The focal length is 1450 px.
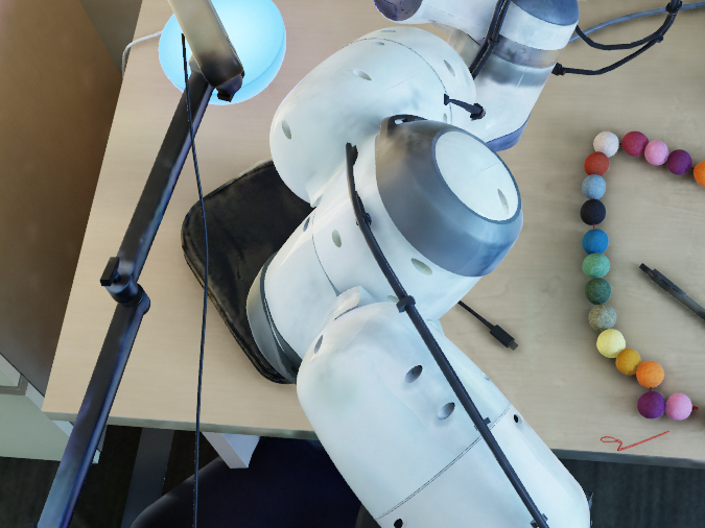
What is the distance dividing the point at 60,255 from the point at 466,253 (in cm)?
126.8

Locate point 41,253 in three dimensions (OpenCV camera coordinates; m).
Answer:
(-0.424, -0.015, 2.000)

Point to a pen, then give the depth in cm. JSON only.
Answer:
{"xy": [665, 287], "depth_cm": 145.3}

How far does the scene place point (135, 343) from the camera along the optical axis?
1537 millimetres

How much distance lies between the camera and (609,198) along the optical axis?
1.52 meters

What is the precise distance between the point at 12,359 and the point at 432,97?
41.93 inches

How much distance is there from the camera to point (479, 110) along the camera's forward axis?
108.0 centimetres

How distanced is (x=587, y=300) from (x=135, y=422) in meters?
0.48

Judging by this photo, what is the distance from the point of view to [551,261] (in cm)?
149.6

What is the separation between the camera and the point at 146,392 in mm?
1510

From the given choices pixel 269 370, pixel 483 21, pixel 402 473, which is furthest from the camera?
pixel 269 370

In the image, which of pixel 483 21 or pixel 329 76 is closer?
pixel 329 76

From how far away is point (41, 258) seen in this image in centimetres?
200.1

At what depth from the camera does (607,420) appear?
1.41m

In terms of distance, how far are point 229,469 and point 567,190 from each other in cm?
81.4

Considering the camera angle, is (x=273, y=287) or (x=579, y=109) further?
(x=579, y=109)

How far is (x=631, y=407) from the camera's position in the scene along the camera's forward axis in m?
1.41

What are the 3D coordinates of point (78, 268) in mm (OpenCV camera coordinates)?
(-296, 5, 1589)
